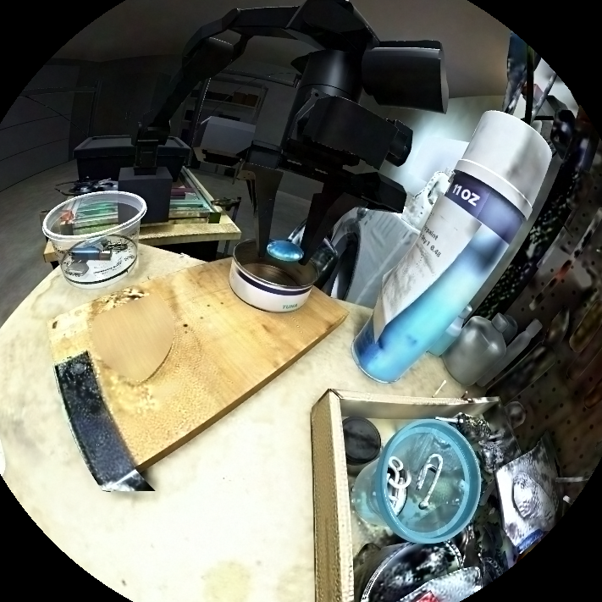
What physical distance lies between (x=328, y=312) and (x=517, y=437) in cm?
32.3

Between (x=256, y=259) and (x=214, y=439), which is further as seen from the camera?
(x=256, y=259)

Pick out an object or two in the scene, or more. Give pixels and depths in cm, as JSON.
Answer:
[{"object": "tall white capped spray can", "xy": [413, 288], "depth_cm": 16.1}, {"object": "blue cup", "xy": [432, 472], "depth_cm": 11.9}, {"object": "blue disc", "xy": [285, 250], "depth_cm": 18.7}, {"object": "blister pack", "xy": [504, 469], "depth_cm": 10.9}, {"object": "transparent round container", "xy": [102, 244], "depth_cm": 14.8}, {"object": "wooden board", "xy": [111, 372], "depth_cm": 11.5}]

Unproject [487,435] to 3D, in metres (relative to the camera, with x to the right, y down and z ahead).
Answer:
(0.183, 0.132, 0.155)

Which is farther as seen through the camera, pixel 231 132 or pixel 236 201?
pixel 236 201

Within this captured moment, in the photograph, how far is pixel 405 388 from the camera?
0.223 metres

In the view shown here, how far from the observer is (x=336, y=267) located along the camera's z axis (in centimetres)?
129.2

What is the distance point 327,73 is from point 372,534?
343mm

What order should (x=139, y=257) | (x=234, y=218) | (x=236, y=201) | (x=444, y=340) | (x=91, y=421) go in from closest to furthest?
(x=91, y=421) < (x=139, y=257) < (x=444, y=340) < (x=236, y=201) < (x=234, y=218)

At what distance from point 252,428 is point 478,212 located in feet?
0.702

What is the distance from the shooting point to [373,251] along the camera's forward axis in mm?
743

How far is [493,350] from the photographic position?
21.1 centimetres

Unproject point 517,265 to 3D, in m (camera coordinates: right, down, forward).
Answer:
(0.325, -0.052, 0.248)

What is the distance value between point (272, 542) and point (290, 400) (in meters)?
0.111

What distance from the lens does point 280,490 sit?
119 millimetres

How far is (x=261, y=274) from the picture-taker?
255 mm

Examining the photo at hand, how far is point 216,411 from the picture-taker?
12.9cm

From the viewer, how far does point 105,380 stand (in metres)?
0.110
